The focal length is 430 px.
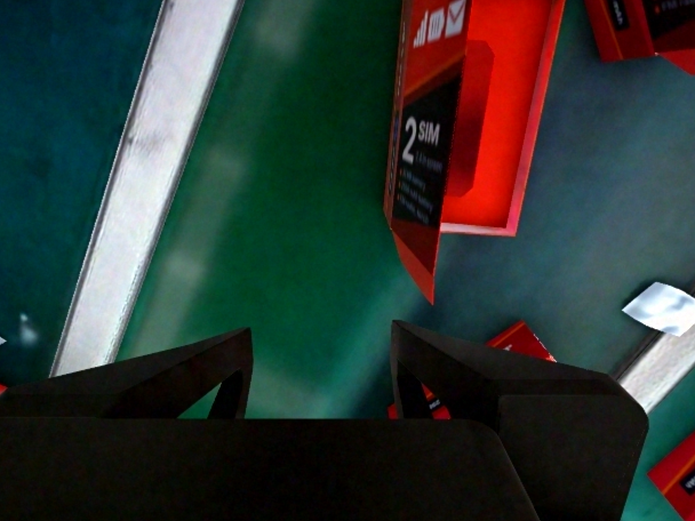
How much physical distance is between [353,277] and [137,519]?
301mm

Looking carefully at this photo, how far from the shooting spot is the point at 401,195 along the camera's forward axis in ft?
0.821

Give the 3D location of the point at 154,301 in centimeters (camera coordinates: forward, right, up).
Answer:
(35.0, -16.0, -3.4)

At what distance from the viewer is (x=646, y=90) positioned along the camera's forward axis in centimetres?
29.7

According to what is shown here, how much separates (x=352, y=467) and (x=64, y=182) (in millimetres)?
339

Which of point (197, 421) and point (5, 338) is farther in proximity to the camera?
point (5, 338)

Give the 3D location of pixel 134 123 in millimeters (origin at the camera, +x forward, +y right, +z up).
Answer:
(291, -147, 94)

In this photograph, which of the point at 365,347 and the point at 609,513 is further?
the point at 365,347

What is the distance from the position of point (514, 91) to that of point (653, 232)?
17.2cm

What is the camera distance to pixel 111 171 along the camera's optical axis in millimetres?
303

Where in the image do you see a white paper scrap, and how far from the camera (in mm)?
(674,304), 346 mm

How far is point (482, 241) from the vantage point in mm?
335

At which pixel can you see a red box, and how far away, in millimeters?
[478,167], 279 millimeters

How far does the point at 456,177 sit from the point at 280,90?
0.166 metres

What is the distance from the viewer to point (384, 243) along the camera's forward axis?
0.334 metres

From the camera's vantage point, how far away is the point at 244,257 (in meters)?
0.337

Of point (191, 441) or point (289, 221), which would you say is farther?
point (289, 221)

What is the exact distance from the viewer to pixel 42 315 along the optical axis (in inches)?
13.54

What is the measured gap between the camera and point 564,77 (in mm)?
293
